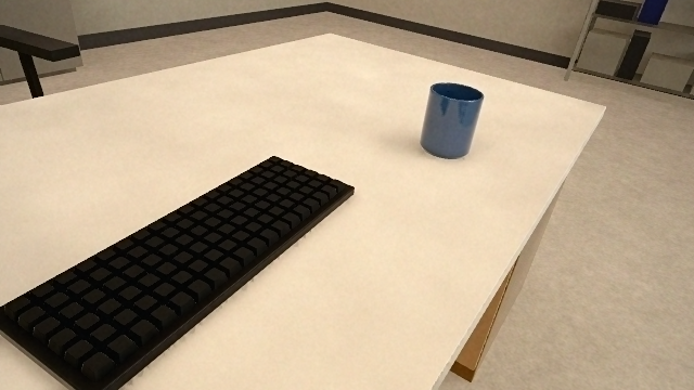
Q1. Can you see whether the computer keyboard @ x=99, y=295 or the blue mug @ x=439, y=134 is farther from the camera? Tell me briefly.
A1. My answer is the blue mug.

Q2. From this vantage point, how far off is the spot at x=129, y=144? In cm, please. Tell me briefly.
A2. I'd estimate 64 centimeters.

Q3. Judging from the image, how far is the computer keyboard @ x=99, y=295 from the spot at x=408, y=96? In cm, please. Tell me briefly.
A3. 70 centimeters

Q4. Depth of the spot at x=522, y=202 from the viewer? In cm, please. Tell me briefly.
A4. It's 62 centimeters away.

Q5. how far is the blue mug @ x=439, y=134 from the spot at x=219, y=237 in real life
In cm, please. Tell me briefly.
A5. approx 37 centimeters

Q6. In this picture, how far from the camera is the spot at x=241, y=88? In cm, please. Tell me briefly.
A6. That's 88 centimeters.

